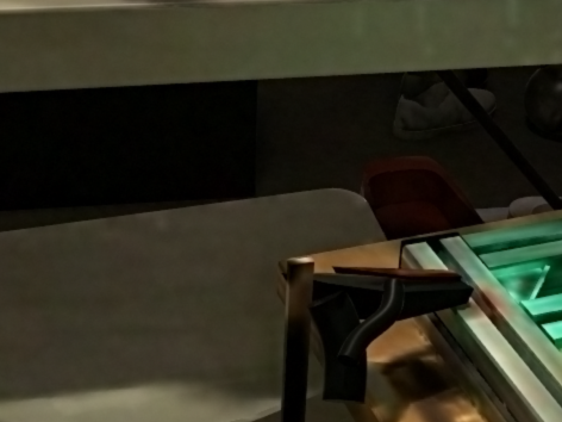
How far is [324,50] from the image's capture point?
76.5 cm

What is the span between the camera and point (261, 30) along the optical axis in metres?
0.747

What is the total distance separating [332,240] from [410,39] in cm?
23.3

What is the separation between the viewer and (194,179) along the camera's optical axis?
7.028 feet

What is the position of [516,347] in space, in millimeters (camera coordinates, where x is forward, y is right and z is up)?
(615, 131, -76)

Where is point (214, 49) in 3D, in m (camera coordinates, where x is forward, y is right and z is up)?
(0.747, -0.043, 0.106)

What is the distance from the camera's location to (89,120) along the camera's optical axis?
2.036 m

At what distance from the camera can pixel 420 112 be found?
2395 mm

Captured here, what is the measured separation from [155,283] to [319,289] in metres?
0.307

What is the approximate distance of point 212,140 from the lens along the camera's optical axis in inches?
82.86

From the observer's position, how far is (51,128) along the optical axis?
2030 millimetres

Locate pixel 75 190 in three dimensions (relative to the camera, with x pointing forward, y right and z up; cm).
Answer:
(210.5, -38.2, 3.8)

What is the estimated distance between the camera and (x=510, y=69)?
2.757m

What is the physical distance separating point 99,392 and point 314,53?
277 millimetres

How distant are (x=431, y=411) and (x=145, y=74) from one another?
0.295 metres

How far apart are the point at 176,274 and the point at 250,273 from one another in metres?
0.059

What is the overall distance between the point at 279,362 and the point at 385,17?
0.257 metres

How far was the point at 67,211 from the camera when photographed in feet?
6.920
